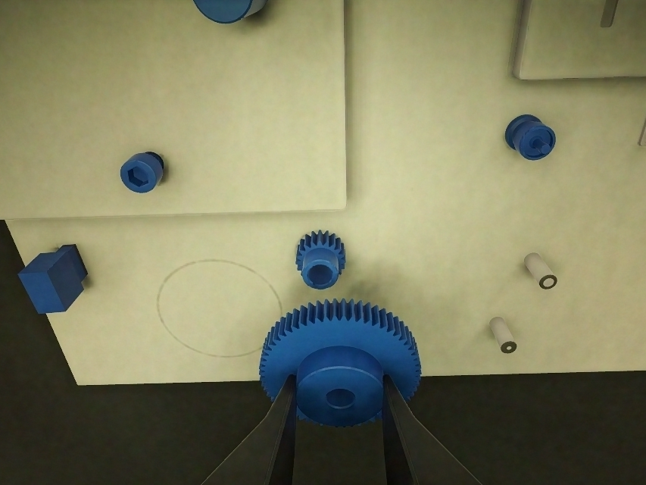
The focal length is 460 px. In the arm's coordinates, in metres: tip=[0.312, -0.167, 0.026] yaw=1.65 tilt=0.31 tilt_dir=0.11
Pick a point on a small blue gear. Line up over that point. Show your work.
Small blue gear: pixel (316, 270)
Where the gripper would land: (338, 291)
Offset right in the image ≈ -0.011 m
Offset up in the image ≈ 0.019 m
Image right, in the arm's axes = (cos(yaw), sin(yaw)) = (cos(1.65), sin(1.65)) = (-0.079, 0.997)
Image up, in the arm's axes = (-sin(yaw), cos(yaw)) = (-0.997, -0.079)
Move = offset right × image right + offset up × image up = -0.011 × (-0.079, 0.997) + 0.019 × (-0.997, -0.079) = (-0.018, -0.012) m
Goal = tip + move = (0.312, -0.167) + (-0.018, -0.012) = (0.294, -0.179) m
Length of the move = √((-0.018)² + (-0.012)²) = 0.022 m
Lined up before moving (within 0.02 m)? 0.022 ≥ 0.02, so no
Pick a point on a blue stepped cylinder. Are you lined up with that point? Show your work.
Blue stepped cylinder: pixel (531, 147)
Where the gripper would land: (338, 291)
Offset right in the image ≈ 0.073 m
Offset up in the image ≈ 0.077 m
Image right, in the arm's axes = (cos(yaw), sin(yaw)) = (cos(1.65), sin(1.65)) = (-0.079, 0.997)
Image up, in the arm's axes = (-sin(yaw), cos(yaw)) = (-0.997, -0.079)
Move = offset right × image right + offset up × image up = 0.073 × (-0.079, 0.997) + 0.077 × (-0.997, -0.079) = (-0.083, 0.067) m
Goal = tip + move = (0.312, -0.167) + (-0.083, 0.067) = (0.229, -0.100) m
Length of the move = √((-0.083)² + 0.067²) = 0.107 m
Lined up (within 0.02 m)? 0.107 ≥ 0.02, so no
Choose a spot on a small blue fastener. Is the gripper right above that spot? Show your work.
Small blue fastener: pixel (147, 165)
Where the gripper would land: (338, 291)
Offset right in the image ≈ -0.069 m
Offset up in the image ≈ 0.077 m
Image right, in the arm's axes = (cos(yaw), sin(yaw)) = (cos(1.65), sin(1.65)) = (-0.079, 0.997)
Image up, in the arm's axes = (-sin(yaw), cos(yaw)) = (-0.997, -0.079)
Move = offset right × image right + offset up × image up = -0.069 × (-0.079, 0.997) + 0.077 × (-0.997, -0.079) = (-0.071, -0.075) m
Goal = tip + move = (0.312, -0.167) + (-0.071, -0.075) = (0.241, -0.242) m
Length of the move = √((-0.071)² + (-0.075)²) = 0.103 m
Lined up (within 0.02 m)? 0.103 ≥ 0.02, so no
